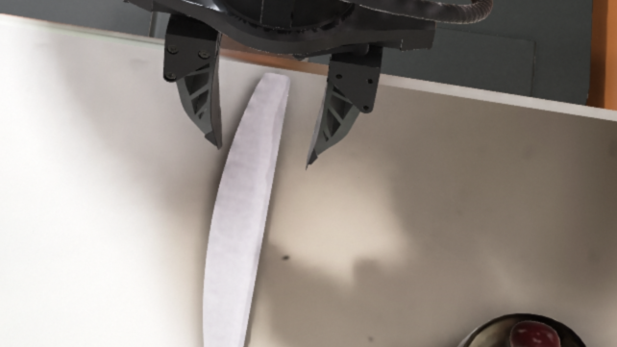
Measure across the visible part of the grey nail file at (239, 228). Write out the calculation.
True size ≈ 2.9 cm
Endpoints: (211, 224), (263, 233)
Size in pixels = √((263 − 211)² + (233 − 224)²) = 53 px
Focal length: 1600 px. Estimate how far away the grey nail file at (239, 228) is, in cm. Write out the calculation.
Depth = focal length × true size ÷ size in pixels = 1600 × 2.9 ÷ 53 = 87.5 cm
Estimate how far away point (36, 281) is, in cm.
87.2
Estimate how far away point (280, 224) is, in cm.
89.6
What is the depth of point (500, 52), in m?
1.86
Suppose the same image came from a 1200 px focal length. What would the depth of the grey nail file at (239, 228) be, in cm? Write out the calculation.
Depth = focal length × true size ÷ size in pixels = 1200 × 2.9 ÷ 53 = 65.7 cm
